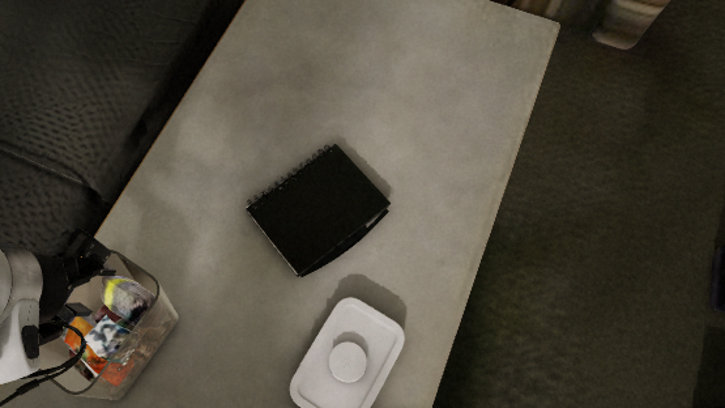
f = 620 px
Question: The black spiral notebook @ [335, 217] — how wide is it in reality? Report lengths in millimetres.
Answer: 180 millimetres

